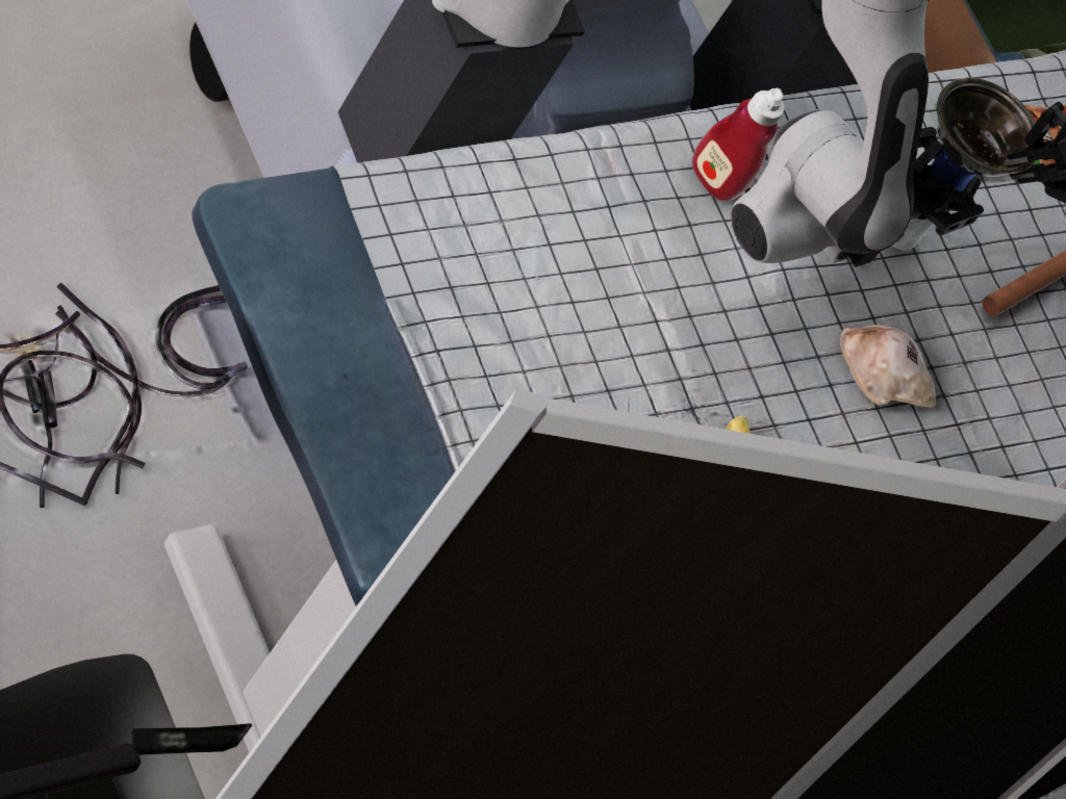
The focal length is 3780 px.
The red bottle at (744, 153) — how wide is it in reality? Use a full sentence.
In reality, the red bottle at (744, 153) is 0.07 metres wide.
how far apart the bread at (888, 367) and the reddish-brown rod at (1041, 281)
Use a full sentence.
The distance from the bread at (888, 367) to the reddish-brown rod at (1041, 281) is 0.28 metres.
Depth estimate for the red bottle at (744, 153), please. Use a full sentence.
Along the camera's viewing axis, the red bottle at (744, 153) is 4.32 metres out.
